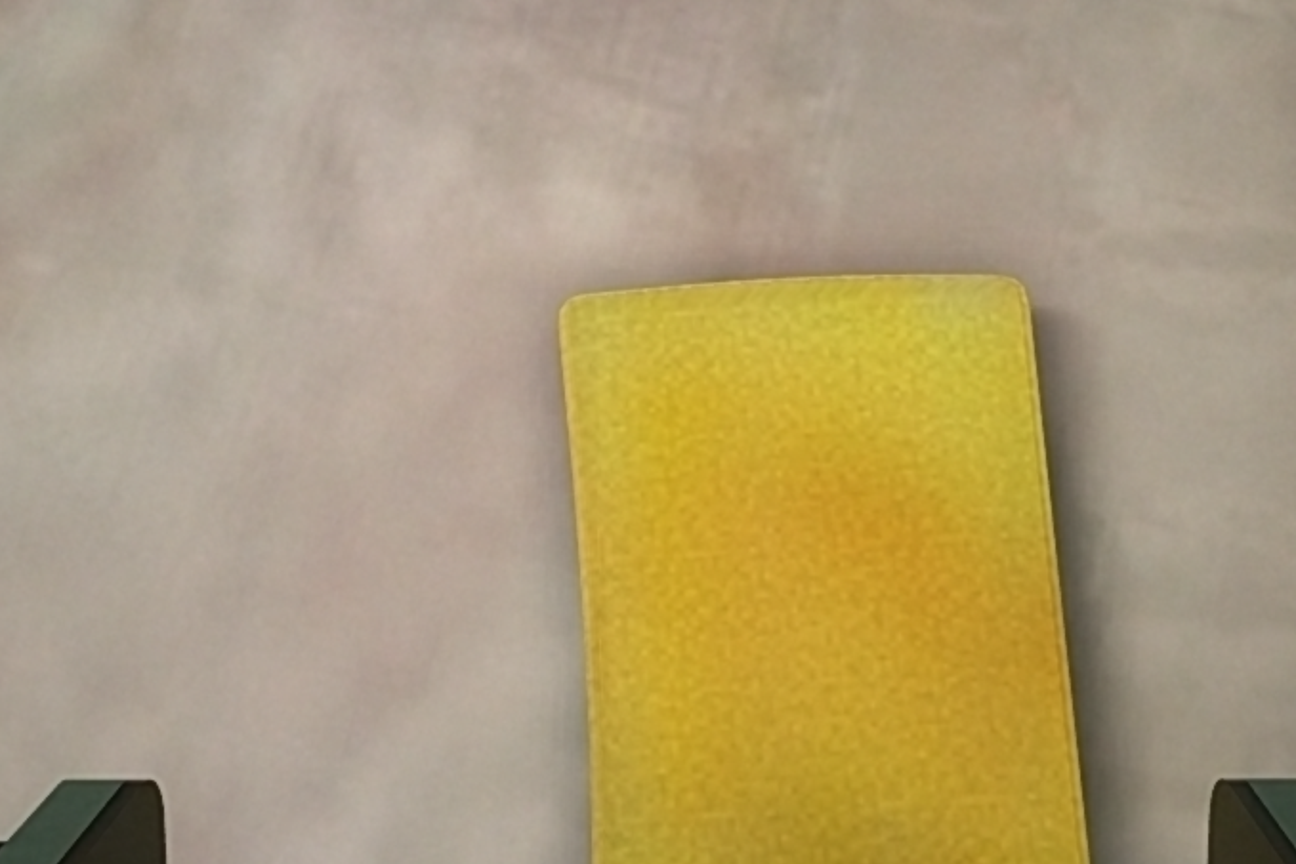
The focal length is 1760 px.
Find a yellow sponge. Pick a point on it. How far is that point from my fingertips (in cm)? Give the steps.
Where the fingertips would meet: at (688, 856), depth ≈ 15.0 cm
Yellow sponge: at (871, 563), depth ≈ 25.1 cm
Ahead = object depth - fingertip depth = 25.1 - 15.0 = 10.1 cm
Right of the fingertips ≈ 2.4 cm
Down from the fingertips ≈ -0.9 cm
Straight-line distance = √(ahead² + right² + down²) = √(10.1² + 2.4² + (-0.9)²) = 10.4 cm
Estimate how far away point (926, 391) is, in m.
0.26
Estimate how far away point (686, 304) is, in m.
0.26
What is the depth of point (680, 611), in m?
0.25
